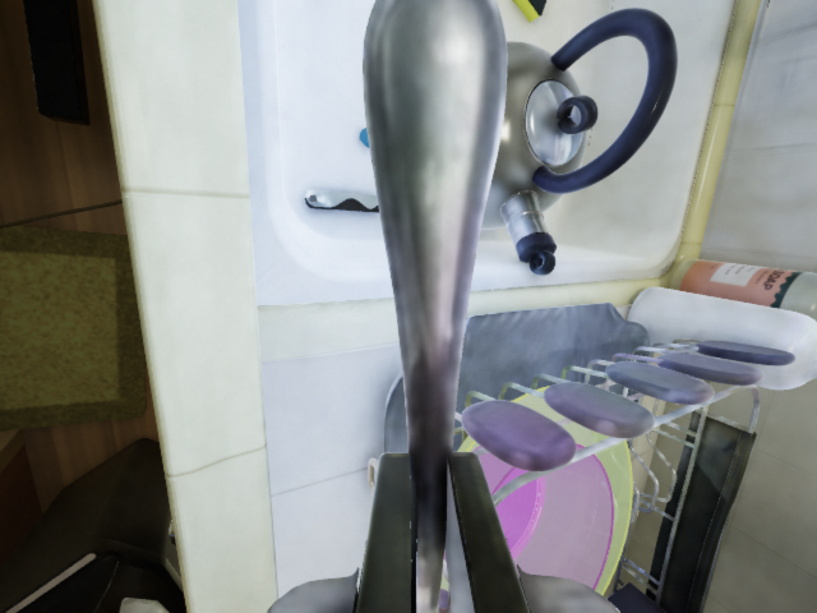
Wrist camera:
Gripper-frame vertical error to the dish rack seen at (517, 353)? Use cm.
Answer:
down: 3.8
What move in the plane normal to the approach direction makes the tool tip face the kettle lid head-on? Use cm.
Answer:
right: 13.1 / up: 16.2
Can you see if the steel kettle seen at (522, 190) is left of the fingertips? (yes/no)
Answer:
no
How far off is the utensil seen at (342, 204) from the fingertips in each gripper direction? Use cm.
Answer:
left: 7.6 / up: 9.4 / forward: 33.5
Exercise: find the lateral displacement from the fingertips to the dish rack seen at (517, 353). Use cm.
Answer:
right: 8.8
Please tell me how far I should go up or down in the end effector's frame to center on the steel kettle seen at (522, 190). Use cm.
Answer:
up: 10.4
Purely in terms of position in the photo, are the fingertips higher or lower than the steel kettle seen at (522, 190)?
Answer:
lower
